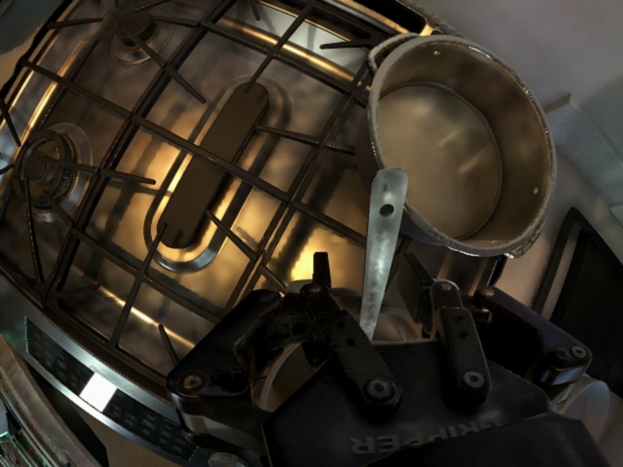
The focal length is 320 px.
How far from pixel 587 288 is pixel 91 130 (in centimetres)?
84.6

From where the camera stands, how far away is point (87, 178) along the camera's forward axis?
37.1 cm

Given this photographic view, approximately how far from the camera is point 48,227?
1.192ft

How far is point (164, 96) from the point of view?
0.391 m

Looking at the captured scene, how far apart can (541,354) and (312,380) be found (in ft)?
0.245

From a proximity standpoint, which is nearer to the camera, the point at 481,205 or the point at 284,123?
the point at 481,205

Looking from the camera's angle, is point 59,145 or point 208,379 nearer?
point 208,379

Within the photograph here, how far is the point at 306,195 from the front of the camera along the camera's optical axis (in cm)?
40.8

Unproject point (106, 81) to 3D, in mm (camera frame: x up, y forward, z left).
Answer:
(234, 381, 315)

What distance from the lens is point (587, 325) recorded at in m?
0.404

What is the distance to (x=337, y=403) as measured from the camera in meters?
0.072

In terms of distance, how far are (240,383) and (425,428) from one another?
0.048m

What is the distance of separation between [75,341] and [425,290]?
1.290 ft

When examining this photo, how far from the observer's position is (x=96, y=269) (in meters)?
0.372

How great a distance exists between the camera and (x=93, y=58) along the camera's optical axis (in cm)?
37.9

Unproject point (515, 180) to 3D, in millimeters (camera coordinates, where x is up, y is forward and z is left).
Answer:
(64, 329, -247)

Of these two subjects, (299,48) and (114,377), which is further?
(299,48)
